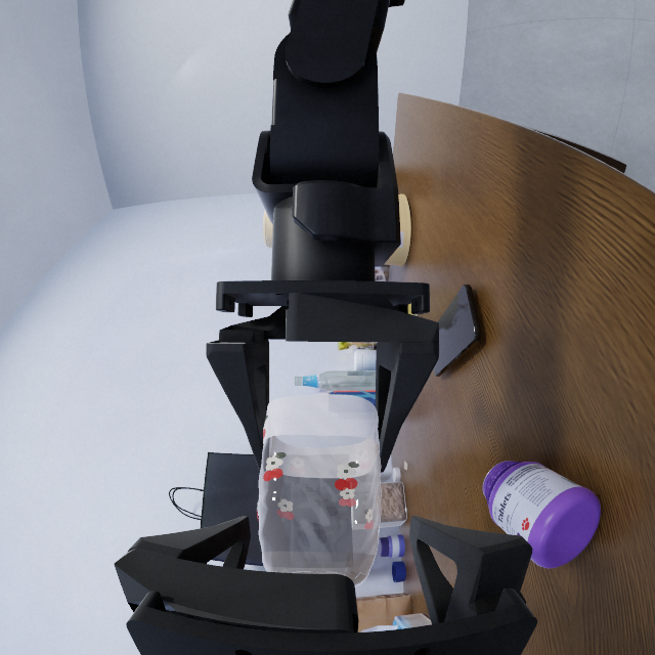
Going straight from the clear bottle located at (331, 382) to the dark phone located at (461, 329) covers 592 mm.
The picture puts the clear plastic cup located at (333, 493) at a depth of 134 mm.
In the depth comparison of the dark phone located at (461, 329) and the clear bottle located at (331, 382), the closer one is the dark phone.
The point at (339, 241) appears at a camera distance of 151 mm.
